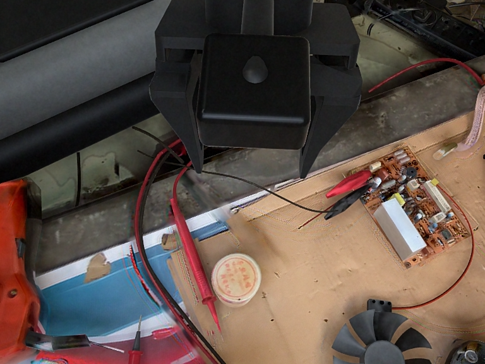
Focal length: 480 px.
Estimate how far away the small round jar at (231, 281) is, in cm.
41.7
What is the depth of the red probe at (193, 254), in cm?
47.3
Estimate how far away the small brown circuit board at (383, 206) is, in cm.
48.0
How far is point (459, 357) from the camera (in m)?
0.413
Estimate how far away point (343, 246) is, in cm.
47.7
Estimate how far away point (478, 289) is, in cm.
45.9
